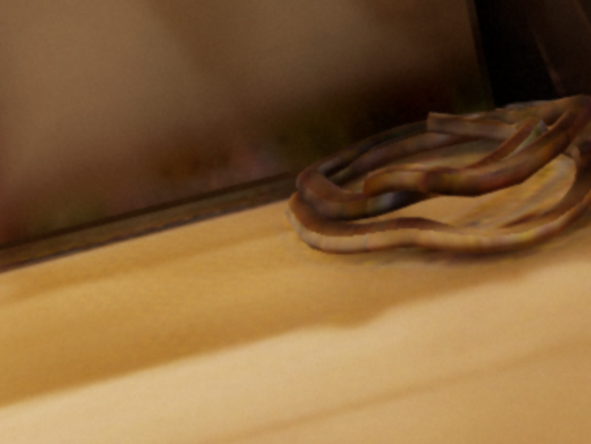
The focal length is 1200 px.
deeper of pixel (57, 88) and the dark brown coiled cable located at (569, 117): pixel (57, 88)
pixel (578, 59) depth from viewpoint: 34.5 centimetres
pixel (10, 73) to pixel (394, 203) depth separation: 6.3 centimetres
